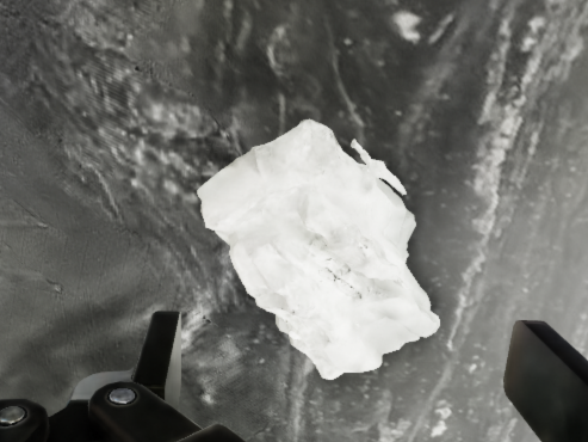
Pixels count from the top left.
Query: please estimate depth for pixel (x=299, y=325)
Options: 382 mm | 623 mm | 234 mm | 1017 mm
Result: 234 mm
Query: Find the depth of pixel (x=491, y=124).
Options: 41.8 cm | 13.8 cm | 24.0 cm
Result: 24.0 cm
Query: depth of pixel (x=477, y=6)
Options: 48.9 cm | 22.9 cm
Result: 22.9 cm
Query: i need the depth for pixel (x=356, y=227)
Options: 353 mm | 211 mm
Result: 211 mm
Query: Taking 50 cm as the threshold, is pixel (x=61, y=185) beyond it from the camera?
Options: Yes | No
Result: No
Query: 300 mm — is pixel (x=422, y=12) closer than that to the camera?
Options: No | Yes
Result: Yes
